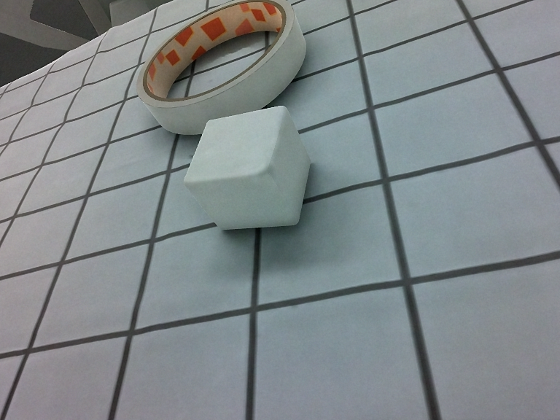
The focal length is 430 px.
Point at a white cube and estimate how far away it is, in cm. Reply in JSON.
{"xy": [230, 152], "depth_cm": 14.3}
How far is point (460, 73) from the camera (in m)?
0.165
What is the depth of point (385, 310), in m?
0.120
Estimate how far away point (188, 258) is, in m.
0.162
